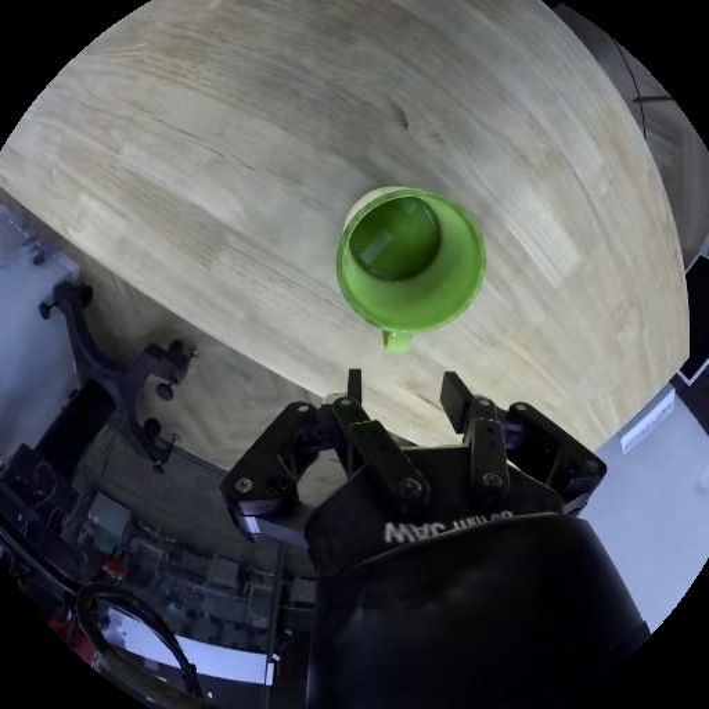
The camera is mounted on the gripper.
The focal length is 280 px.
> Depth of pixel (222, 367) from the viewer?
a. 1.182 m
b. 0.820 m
a.
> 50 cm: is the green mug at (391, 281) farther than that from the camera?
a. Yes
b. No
b.
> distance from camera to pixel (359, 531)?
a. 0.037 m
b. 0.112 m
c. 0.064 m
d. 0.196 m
c.
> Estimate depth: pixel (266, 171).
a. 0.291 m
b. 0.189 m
b.
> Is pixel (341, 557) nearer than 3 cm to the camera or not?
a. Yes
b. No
b.
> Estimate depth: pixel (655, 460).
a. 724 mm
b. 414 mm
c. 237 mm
a.
